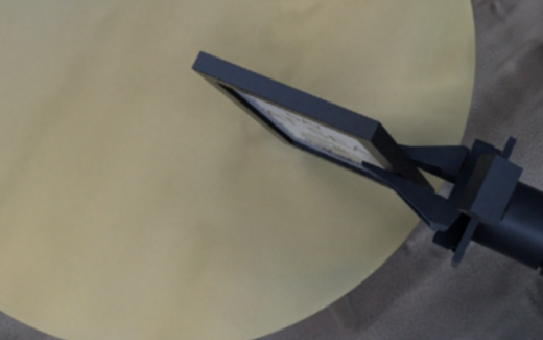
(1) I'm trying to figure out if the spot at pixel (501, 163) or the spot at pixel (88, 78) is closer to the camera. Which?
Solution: The spot at pixel (501, 163).
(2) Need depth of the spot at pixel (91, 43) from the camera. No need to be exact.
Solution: 36 inches.
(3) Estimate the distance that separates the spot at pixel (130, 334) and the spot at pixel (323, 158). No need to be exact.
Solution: 10 inches.
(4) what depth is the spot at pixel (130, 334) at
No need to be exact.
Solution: 33 inches.
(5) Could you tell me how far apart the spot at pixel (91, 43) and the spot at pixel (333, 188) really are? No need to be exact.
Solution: 11 inches.
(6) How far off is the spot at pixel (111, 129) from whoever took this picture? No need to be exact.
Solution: 35 inches.
